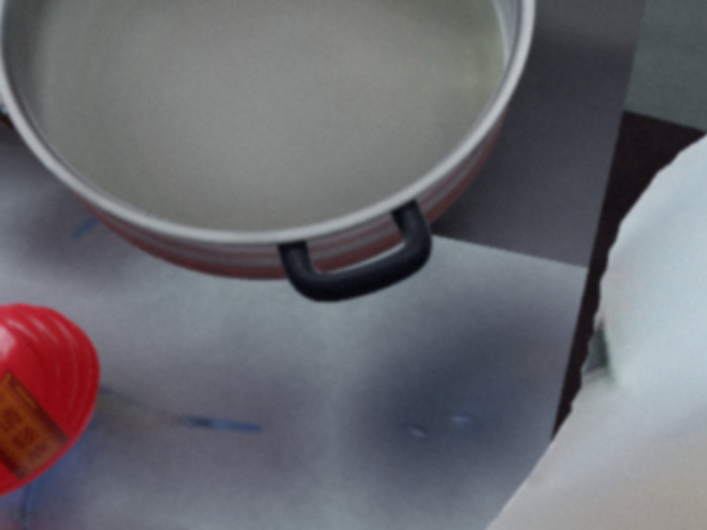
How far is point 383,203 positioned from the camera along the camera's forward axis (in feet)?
2.417

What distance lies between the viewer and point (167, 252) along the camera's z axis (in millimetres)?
790

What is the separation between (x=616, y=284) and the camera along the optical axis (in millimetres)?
772

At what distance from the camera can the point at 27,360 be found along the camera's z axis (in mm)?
795

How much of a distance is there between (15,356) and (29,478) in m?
0.106

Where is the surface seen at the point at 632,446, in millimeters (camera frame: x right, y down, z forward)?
(150, 97, 718)

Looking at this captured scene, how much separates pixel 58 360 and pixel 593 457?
1.056ft

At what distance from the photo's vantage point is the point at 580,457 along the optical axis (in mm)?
721

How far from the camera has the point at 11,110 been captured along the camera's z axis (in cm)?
77.6

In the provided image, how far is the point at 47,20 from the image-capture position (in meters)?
0.877

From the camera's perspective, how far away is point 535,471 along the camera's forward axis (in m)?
0.729

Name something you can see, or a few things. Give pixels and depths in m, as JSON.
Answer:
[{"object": "round metal pot", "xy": [349, 63], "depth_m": 0.857}]

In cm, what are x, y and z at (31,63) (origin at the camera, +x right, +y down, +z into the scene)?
(-19.7, -12.3, 84.9)
